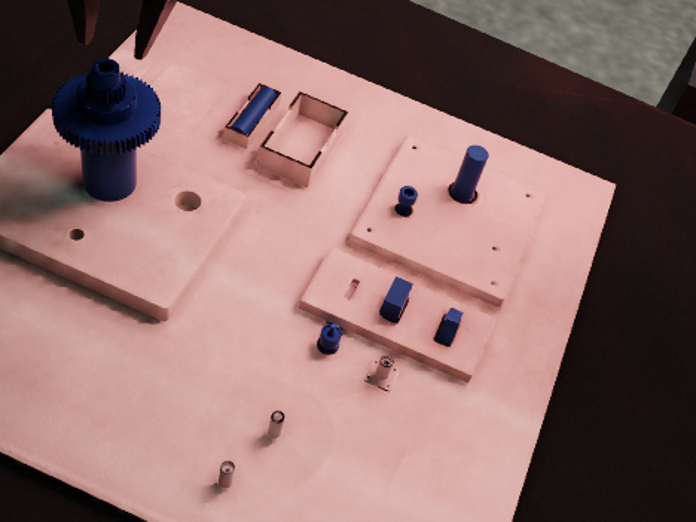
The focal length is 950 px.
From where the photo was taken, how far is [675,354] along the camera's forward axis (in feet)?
2.087

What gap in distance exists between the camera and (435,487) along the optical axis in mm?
541

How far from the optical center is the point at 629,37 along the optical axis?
2.149 meters

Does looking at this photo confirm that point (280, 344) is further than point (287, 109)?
No

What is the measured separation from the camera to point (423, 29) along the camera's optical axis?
80.6cm

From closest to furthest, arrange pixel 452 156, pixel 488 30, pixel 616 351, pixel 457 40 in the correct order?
pixel 616 351
pixel 452 156
pixel 457 40
pixel 488 30

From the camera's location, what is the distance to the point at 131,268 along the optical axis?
0.582 m

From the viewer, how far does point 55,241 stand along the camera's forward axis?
584 millimetres

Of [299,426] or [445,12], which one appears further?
[445,12]

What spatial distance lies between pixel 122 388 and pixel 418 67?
1.224 ft

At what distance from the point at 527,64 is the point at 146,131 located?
1.225ft

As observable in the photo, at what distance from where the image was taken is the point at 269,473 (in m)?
0.530

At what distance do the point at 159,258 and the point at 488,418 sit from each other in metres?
0.223

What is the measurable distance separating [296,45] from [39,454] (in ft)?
1.286

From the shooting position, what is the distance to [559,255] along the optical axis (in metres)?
0.665

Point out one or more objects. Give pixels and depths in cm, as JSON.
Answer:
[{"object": "blue cylinder", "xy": [473, 152], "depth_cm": 64.1}]

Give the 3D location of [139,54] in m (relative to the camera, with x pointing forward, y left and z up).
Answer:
(0.513, 0.112, 0.111)

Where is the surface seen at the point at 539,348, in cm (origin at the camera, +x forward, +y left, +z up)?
(61.2, -12.4, -5.7)
